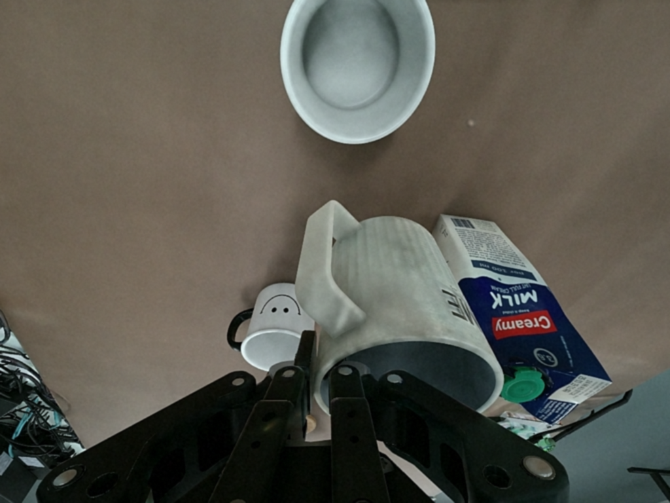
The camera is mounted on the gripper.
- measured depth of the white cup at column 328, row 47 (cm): 24.3
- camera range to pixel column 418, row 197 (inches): 13.1
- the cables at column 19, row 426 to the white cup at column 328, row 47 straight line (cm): 101.8
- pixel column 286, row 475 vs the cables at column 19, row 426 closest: pixel column 286, row 475
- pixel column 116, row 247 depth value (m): 0.373
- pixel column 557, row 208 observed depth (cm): 34.5
